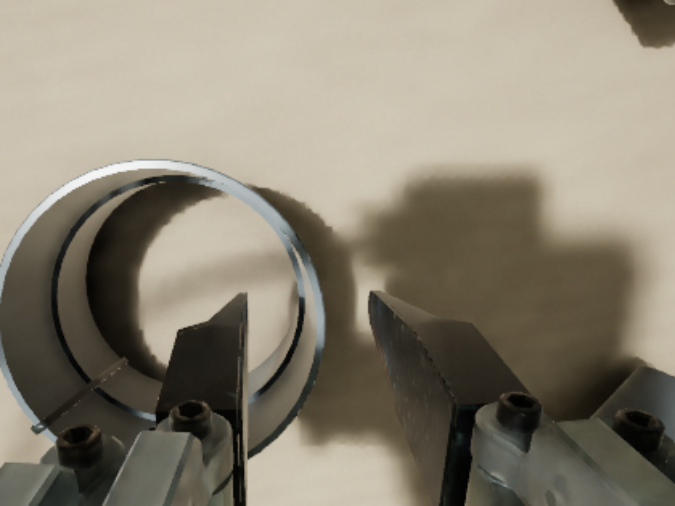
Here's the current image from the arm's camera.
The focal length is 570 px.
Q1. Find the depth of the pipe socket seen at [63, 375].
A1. approximately 14.3 cm

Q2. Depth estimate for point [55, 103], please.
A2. approximately 17.4 cm

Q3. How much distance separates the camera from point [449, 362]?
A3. approximately 9.1 cm

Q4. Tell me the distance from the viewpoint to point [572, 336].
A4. approximately 20.5 cm

